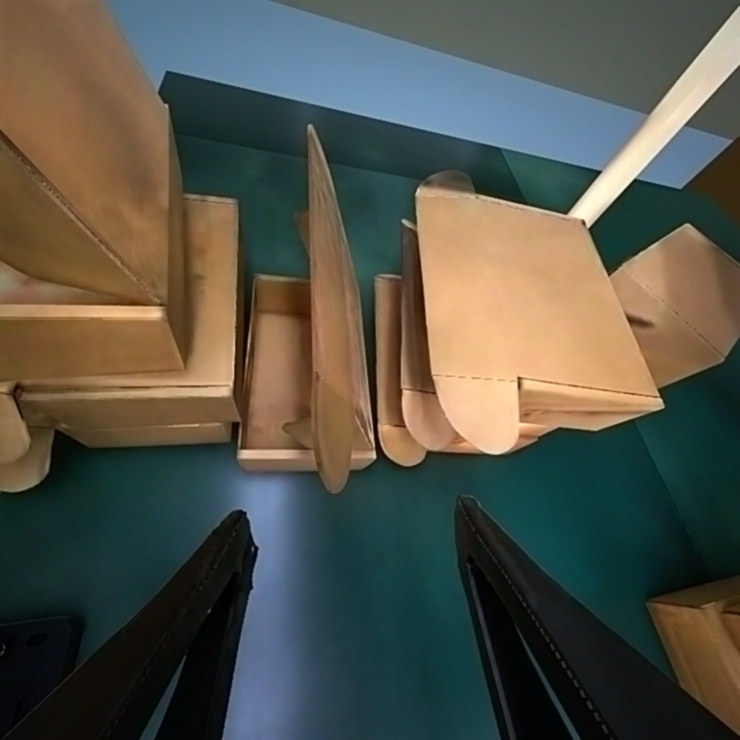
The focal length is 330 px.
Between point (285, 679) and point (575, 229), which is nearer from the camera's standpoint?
point (285, 679)

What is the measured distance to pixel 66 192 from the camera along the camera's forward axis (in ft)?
0.368

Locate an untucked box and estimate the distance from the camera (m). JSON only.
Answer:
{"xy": [521, 337], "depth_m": 0.221}

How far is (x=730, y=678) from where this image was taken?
0.268m

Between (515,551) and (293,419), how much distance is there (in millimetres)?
283

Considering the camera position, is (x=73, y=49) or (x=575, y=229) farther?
(x=575, y=229)

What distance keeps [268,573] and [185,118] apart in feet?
2.179

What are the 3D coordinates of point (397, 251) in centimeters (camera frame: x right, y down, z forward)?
(4.1, -17.8, 49.9)

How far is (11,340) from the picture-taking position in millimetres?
152

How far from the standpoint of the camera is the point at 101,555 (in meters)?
0.250

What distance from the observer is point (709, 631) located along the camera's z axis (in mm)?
281

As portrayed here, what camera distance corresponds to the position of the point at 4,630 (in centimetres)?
20.4

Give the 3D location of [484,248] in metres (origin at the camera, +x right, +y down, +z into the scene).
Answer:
(0.089, -0.095, 0.257)

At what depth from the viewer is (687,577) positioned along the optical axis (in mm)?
357

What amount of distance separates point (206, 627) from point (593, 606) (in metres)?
0.388

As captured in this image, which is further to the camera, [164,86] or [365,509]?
[164,86]

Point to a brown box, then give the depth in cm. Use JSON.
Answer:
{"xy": [297, 350], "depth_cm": 36.9}

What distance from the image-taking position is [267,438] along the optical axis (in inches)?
12.50

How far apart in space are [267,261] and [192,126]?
0.304 metres
